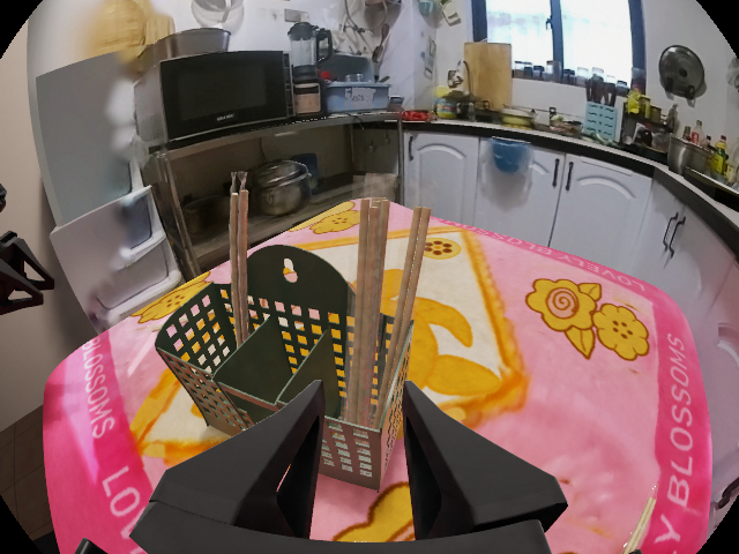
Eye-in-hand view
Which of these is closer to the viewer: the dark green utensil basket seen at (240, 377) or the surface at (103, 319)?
dark green utensil basket seen at (240, 377)
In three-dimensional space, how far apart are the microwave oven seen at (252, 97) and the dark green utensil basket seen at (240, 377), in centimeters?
97
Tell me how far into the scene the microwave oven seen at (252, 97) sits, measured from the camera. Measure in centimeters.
81
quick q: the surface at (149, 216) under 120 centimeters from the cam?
Yes
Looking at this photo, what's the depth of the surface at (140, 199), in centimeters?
67
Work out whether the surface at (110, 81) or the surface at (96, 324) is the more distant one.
surface at (96, 324)
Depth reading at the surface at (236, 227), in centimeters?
21
